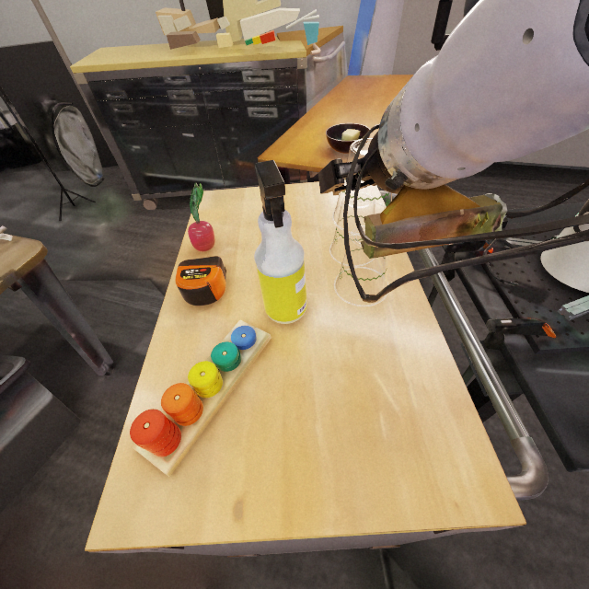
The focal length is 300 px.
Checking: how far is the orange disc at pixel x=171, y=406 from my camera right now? 35 centimetres
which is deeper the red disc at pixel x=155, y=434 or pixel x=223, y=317 pixel x=223, y=317
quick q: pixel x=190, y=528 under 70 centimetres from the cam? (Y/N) Y
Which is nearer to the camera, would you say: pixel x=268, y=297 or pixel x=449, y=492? pixel x=449, y=492
